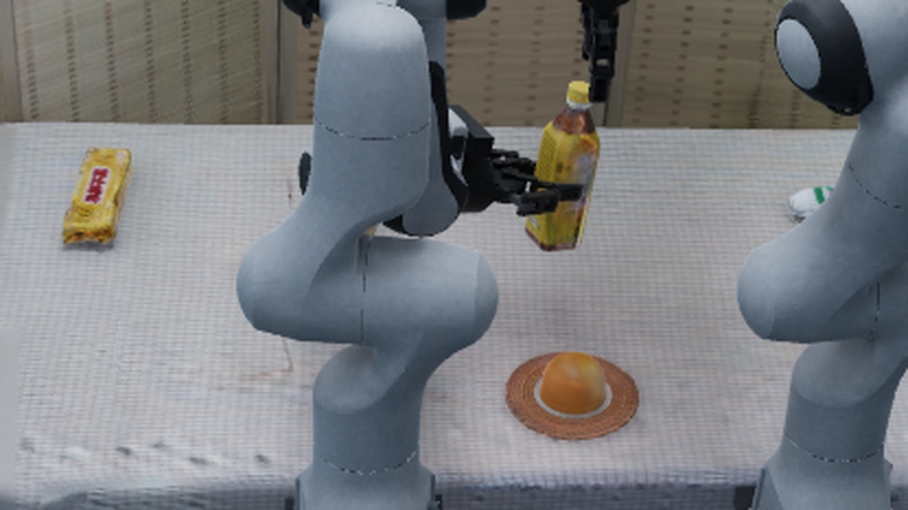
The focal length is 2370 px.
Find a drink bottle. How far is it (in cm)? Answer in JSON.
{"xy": [559, 158], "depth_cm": 278.6}
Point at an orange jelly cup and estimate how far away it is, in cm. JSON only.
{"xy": [565, 379], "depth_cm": 274.7}
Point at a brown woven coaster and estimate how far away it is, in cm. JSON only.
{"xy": [517, 381], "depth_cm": 280.3}
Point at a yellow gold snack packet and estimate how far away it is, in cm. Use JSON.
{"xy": [79, 222], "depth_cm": 292.9}
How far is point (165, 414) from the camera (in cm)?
270.8
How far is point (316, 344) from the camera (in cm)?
283.4
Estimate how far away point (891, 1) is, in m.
2.157
